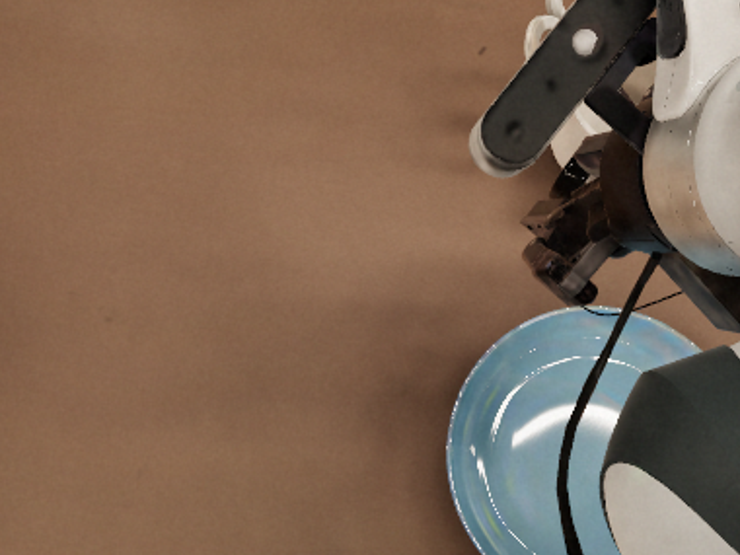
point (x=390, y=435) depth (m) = 0.796
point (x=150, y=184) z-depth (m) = 0.835
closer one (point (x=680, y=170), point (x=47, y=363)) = point (x=680, y=170)
